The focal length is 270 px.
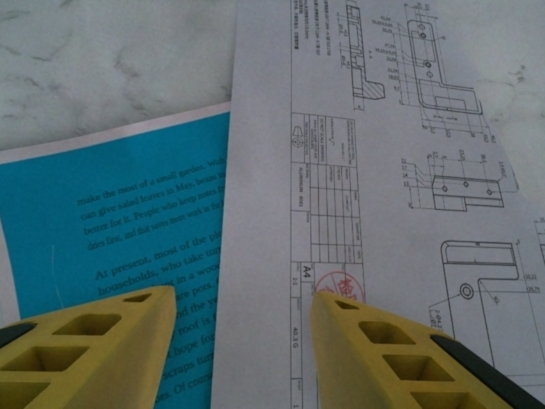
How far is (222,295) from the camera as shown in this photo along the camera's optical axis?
112 mm

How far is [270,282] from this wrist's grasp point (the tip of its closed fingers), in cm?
2.4

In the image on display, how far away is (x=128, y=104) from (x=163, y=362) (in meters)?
0.116

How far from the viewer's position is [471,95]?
16.4 centimetres

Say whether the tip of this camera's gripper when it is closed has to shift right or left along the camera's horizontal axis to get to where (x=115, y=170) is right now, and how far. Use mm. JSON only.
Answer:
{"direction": "left", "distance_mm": 62}

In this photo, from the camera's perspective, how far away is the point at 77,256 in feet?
0.363

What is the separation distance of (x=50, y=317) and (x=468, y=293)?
161mm

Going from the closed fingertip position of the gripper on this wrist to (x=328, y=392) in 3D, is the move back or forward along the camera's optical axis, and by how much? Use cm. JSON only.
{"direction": "back", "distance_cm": 2.3}

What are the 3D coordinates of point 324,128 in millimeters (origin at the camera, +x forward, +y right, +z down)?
(139, 27, -39)

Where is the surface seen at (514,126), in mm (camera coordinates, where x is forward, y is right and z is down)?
(162, 145, -47)

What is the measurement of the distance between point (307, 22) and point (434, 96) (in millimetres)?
86

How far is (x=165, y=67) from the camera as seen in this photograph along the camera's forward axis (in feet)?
0.459

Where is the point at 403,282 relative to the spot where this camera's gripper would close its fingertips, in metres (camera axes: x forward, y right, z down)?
(0.033, 0.071, 0.004)

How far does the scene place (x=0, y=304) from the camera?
102 mm

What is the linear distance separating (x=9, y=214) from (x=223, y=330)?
0.325 ft

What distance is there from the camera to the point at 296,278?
0.390 ft

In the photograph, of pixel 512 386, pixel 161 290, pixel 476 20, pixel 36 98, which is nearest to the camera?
pixel 512 386

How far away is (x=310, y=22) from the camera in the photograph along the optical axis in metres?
0.155

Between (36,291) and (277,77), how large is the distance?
14.4 centimetres

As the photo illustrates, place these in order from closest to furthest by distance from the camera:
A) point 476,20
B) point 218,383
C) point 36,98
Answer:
point 218,383
point 36,98
point 476,20

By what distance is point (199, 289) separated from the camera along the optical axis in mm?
113

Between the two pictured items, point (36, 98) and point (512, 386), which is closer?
point (512, 386)

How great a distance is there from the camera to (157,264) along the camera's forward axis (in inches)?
4.49

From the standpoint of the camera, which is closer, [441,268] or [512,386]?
[512,386]

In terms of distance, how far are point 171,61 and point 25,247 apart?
109 mm

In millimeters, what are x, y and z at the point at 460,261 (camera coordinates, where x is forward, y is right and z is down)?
(133, 92, 28)
